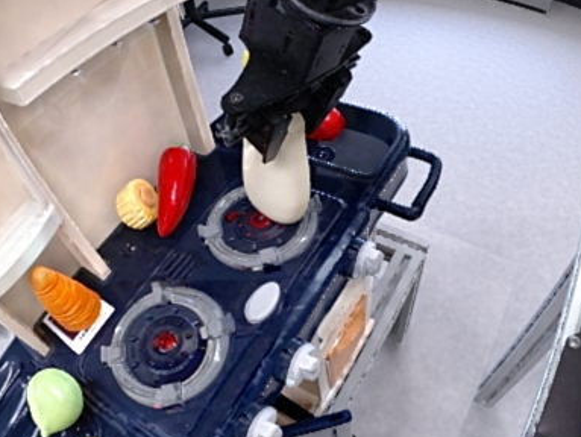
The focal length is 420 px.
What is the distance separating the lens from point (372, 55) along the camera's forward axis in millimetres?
1545

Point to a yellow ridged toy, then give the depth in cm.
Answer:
(137, 208), 29.3 cm

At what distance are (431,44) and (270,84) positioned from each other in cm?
165.9

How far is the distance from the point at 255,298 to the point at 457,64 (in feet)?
4.991

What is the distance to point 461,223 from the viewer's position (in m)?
0.948

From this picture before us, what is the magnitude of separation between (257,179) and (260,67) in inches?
3.71

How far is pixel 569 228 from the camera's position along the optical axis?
2.950 ft

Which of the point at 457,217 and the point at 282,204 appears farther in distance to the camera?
the point at 457,217

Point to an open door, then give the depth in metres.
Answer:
(332,428), 0.261 metres

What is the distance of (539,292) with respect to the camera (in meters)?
0.797

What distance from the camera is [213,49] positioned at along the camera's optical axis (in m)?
1.742

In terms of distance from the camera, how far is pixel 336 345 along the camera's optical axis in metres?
0.372

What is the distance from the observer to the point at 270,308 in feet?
0.824

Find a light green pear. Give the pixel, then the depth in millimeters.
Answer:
[46, 395], 195 millimeters

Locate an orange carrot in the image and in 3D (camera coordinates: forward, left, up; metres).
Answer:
(47, 287), at (0.234, 0.155, -0.039)

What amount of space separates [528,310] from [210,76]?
1365mm

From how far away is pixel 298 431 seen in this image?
25.6 cm

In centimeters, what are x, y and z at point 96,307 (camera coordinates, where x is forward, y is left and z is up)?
(26.8, 13.7, -5.8)

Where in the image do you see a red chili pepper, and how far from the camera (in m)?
(182,164), 0.320 m

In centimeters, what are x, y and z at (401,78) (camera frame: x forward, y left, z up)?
(141.1, -38.4, 51.0)

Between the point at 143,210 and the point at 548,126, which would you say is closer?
the point at 143,210

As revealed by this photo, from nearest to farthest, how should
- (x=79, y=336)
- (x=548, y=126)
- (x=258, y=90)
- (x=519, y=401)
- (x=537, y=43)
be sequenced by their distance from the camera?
(x=258, y=90)
(x=79, y=336)
(x=519, y=401)
(x=548, y=126)
(x=537, y=43)
